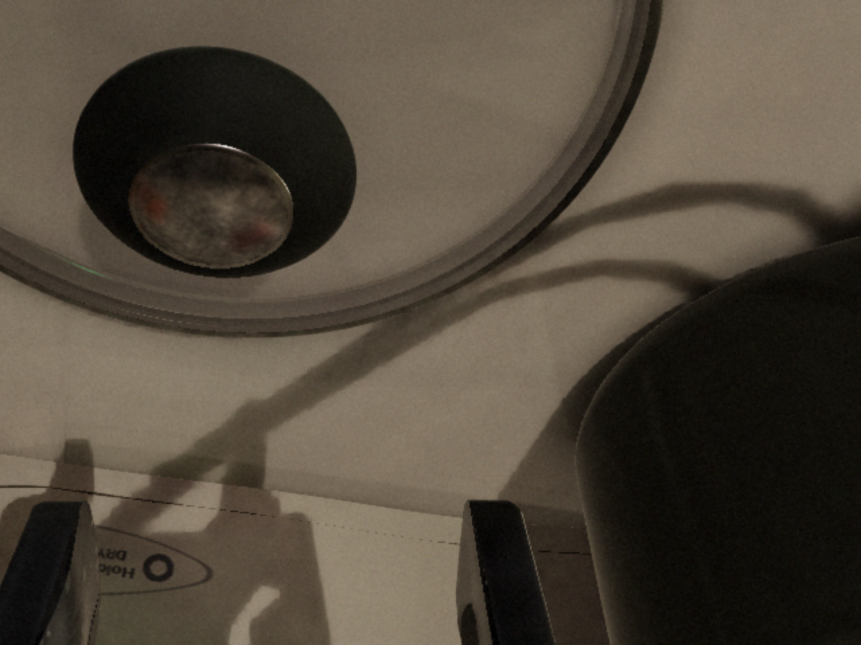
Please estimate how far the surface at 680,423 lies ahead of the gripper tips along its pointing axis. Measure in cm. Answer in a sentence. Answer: Measured along the approach axis, the fingertips are short of the surface at 680,423 by 10.1 centimeters.
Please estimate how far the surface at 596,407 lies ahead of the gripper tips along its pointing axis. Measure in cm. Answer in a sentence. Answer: Measured along the approach axis, the fingertips are short of the surface at 596,407 by 13.5 centimeters.
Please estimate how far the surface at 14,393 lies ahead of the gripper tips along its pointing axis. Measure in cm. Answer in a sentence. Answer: Measured along the approach axis, the fingertips are short of the surface at 14,393 by 15.5 centimeters.
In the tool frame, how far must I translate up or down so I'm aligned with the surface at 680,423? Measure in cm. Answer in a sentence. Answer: The up/down offset of the surface at 680,423 from the tool axis, in the gripper's own frame, is 5.9 centimeters down.
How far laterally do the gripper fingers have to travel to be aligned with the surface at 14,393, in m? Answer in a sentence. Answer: Compared with the fingertips, the surface at 14,393 sits off to the side by 0.105 meters left.
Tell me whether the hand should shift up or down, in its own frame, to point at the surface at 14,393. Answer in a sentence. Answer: In the end effector's frame, pointing straight at the surface at 14,393 requires the gripper to move down.
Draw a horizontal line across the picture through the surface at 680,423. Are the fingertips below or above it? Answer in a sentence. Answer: The fingertips appear below the surface at 680,423 in the picture.
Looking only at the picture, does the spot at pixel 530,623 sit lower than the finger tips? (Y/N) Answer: Y.
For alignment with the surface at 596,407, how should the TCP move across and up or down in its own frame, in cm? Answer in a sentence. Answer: Aligning the claw with the surface at 596,407 in the tool frame takes 8.8 centimeters right and 7.9 centimeters down.
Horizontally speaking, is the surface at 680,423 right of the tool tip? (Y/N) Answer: Y
